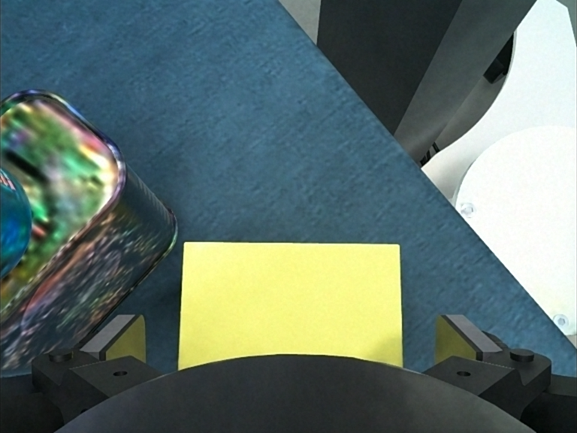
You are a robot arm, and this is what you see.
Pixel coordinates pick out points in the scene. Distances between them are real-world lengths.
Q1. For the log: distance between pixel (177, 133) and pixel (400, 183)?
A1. 10.4 centimeters.

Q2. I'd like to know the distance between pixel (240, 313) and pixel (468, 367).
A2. 9.2 centimeters.

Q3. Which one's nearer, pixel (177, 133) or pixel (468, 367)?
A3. Pixel (468, 367).

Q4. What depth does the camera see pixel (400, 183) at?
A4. 27.0 centimeters.

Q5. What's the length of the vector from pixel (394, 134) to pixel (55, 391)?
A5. 57.8 centimeters.

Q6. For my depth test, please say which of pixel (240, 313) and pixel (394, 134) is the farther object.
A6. Pixel (394, 134).

